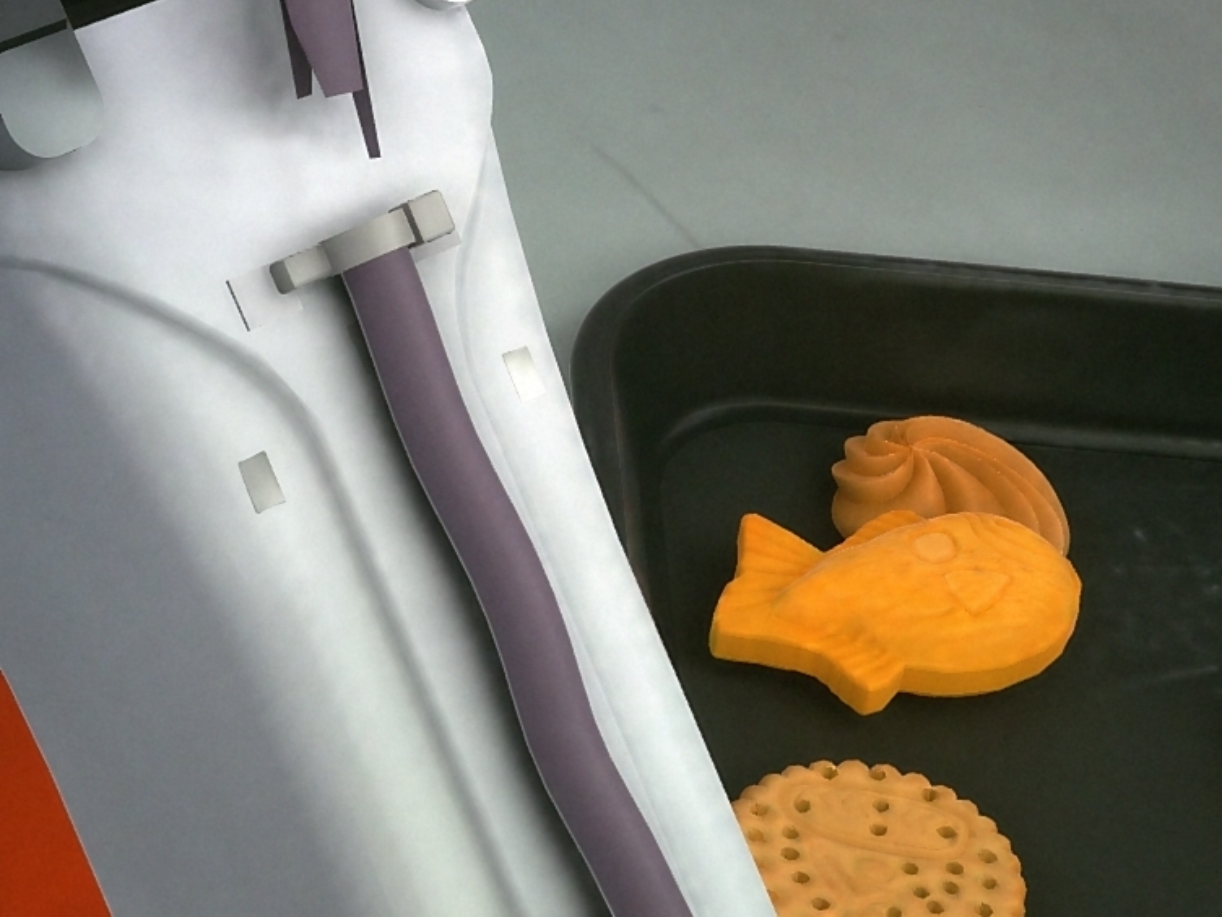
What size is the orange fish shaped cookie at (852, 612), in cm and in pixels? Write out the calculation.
Actual span: about 5.9 cm
Opposite edges: (715, 612), (1078, 612)
Span in the image = 1078 - 715 = 363 px
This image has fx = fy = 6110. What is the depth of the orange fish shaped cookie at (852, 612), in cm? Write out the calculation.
Depth = focal length * actual span / span in the image = 6110 * 5.9 / 363 = 99.3 cm
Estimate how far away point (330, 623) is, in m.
0.576
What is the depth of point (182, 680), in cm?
58.3
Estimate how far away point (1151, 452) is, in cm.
104.5
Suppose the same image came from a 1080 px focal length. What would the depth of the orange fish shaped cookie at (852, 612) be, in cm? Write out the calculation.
Depth = focal length * actual span / span in the image = 1080 * 5.9 / 363 = 17.6 cm
